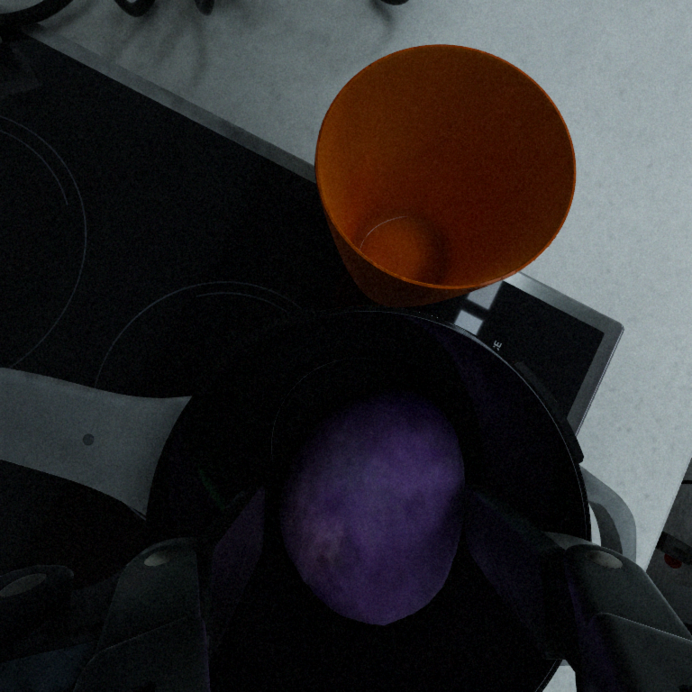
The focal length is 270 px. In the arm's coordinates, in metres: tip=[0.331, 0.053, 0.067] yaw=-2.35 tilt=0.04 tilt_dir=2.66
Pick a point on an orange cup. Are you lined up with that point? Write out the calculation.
Orange cup: pixel (443, 177)
Spot straight below the gripper: (357, 464)
Error right in the image ≈ 0.038 m
Error up in the image ≈ 0.139 m
Image right, in the arm's axes = (cos(yaw), sin(yaw)) = (cos(-2.35), sin(-2.35)) = (-0.703, -0.711)
Image up, in the arm's axes = (-sin(yaw), cos(yaw)) = (0.711, -0.703)
Move = error right · image right + error up · image up = 0.038 · (-0.703, -0.711) + 0.139 · (0.711, -0.703) = (0.072, -0.125) m
Target = tip + move = (0.331, 0.053) + (0.072, -0.125) = (0.403, -0.072) m
Length of the move = √(0.072² + (-0.125)²) = 0.144 m
Lined up (within 0.02 m)? 0.144 ≥ 0.02, so no
